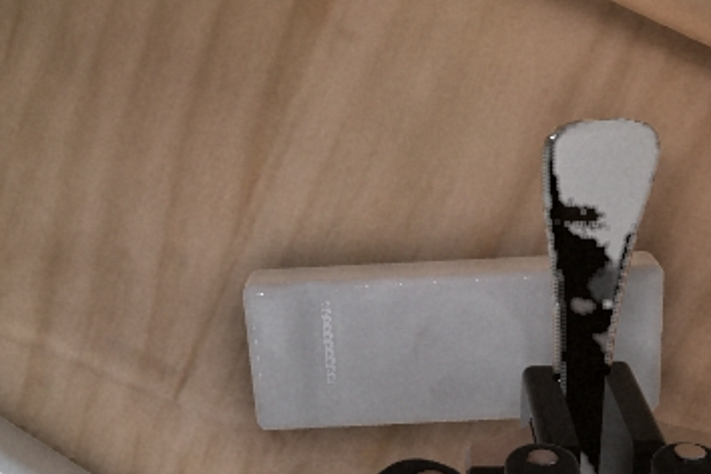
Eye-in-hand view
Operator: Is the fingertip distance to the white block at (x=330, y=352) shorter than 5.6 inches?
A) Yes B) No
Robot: A) Yes
